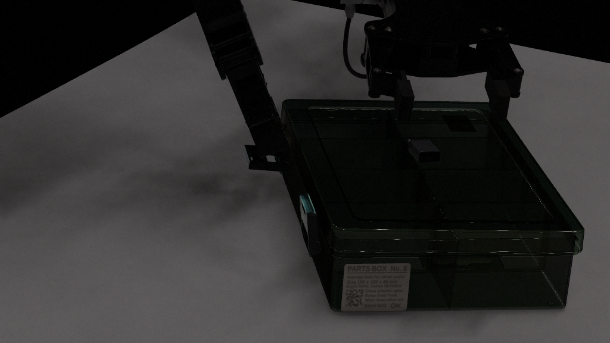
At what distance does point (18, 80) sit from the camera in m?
2.422

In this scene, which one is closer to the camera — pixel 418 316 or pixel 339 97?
pixel 418 316

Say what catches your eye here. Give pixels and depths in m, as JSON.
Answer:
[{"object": "small grey usb adapter", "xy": [420, 150], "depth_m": 1.025}]

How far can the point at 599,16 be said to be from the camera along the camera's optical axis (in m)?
2.282

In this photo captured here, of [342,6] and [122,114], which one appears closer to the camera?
[122,114]

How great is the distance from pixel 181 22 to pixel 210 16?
0.383 metres

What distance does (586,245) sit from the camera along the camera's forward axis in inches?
41.80

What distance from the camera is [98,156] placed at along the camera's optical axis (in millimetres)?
1145

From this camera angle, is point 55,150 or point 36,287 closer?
point 36,287

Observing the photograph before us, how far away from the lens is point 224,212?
3.526 ft

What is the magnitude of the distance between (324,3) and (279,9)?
3.328 feet

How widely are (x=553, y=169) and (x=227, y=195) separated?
21.5cm

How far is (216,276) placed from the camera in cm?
99.4

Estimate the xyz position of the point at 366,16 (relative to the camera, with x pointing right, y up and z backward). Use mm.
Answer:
(48, 121, -1443)

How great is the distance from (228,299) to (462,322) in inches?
4.82

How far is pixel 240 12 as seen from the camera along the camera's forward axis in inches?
40.40

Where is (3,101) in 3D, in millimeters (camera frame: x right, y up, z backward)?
(-393, 91, -2417)

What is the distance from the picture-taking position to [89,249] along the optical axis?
1.016 metres
